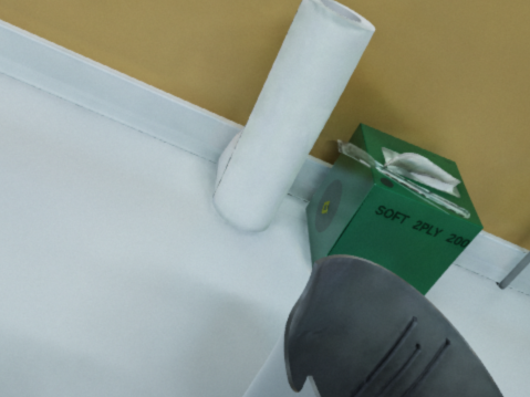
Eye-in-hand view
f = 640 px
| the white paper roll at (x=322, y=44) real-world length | 21.9 cm |
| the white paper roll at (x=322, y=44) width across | 6.2 cm |
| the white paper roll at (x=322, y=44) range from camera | 50.9 cm |
